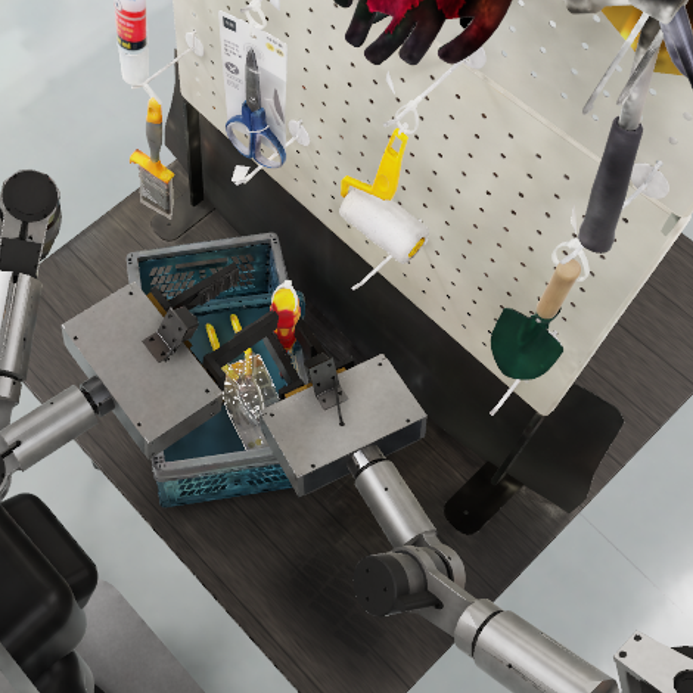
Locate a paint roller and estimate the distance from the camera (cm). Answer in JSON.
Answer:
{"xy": [367, 208], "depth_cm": 100.2}

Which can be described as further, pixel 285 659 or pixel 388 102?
pixel 285 659

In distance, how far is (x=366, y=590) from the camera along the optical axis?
957 mm

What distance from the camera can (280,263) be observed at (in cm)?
138.3

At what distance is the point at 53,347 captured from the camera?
57.90 inches

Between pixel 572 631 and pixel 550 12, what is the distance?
1.52 metres

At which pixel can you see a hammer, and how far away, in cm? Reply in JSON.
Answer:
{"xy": [683, 30], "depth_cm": 59.3}

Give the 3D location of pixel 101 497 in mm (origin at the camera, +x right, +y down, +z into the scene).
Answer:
(-485, 298, 2101)

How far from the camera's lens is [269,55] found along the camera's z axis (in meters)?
0.95

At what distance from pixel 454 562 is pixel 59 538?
1.558 feet

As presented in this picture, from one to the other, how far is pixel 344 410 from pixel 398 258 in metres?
0.17

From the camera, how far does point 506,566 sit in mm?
1406

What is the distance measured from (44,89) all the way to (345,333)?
4.472ft

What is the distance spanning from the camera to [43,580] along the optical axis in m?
1.14

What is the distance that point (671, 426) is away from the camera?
2.27 meters

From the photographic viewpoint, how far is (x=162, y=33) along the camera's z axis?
2.59 meters

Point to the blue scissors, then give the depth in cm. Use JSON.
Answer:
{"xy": [244, 53], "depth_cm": 97.0}

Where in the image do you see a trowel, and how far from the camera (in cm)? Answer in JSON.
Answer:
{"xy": [512, 333], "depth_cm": 99.4}

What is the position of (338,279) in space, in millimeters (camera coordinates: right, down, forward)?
(-13, -89, 1420)
